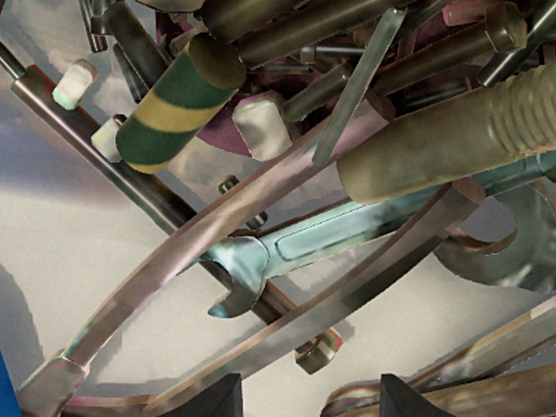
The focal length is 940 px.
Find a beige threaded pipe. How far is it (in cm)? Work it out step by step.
Location: (467, 143)
Edge pixels: (451, 97), (476, 172)
Size in pixels = sqrt((476 - 451)^2 + (172 - 97)^2) = 79 px
Real size ≈ 1.6 cm
Depth = focal length * real size / size in pixels = 940 * 1.6 / 79 = 19.0 cm
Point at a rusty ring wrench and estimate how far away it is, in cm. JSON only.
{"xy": [552, 382], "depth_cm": 24.8}
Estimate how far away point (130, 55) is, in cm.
21.3
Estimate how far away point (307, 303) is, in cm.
24.8
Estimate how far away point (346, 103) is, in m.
0.193
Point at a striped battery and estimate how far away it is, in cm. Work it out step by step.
Location: (140, 138)
Edge pixels: (155, 84), (205, 124)
Size in pixels = sqrt((205 - 155)^2 + (124 - 84)^2) = 64 px
Real size ≈ 1.4 cm
Depth = focal length * real size / size in pixels = 940 * 1.4 / 64 = 20.6 cm
